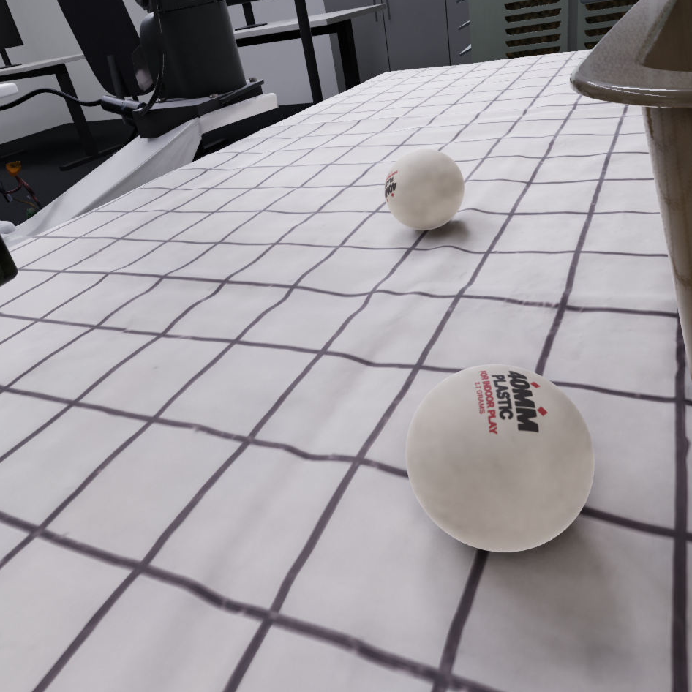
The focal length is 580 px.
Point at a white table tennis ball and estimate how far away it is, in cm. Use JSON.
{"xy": [483, 481], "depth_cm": 11.1}
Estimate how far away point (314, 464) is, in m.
0.167
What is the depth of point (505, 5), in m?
0.887
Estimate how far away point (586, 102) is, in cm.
48.4
